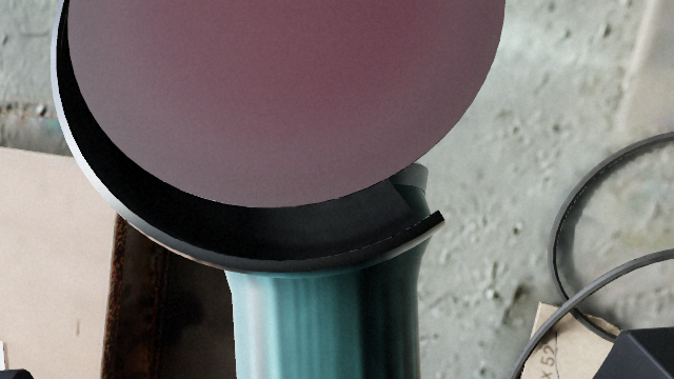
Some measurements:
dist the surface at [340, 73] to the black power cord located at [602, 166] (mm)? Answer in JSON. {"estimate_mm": 232}
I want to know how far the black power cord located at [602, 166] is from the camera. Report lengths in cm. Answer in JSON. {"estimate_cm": 26.0}
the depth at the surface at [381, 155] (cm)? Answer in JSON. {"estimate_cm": 8.3}
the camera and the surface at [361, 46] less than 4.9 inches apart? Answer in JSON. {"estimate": true}
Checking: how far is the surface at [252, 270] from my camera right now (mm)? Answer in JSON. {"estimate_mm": 90}
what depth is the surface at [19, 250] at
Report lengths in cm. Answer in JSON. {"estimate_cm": 29.0}
